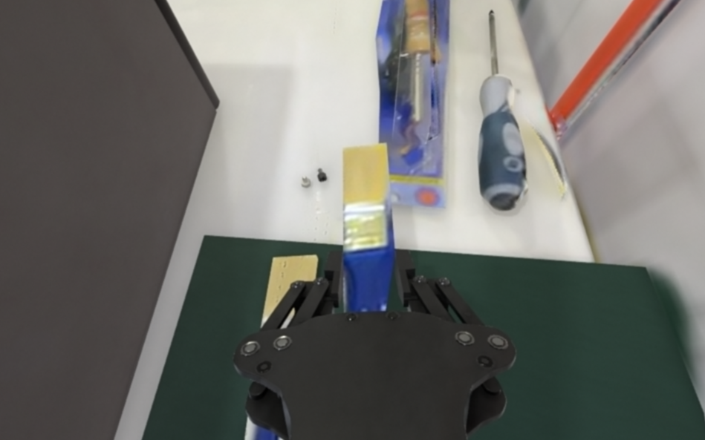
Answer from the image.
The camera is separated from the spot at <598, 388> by 18.7 cm.
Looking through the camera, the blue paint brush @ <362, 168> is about 20.1 cm away.
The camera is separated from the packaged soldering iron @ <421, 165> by 25.7 cm.
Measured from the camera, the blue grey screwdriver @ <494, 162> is 22.4 cm away.
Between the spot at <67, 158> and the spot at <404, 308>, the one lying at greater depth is the spot at <404, 308>.
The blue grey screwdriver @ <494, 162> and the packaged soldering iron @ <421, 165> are 5.6 cm apart.
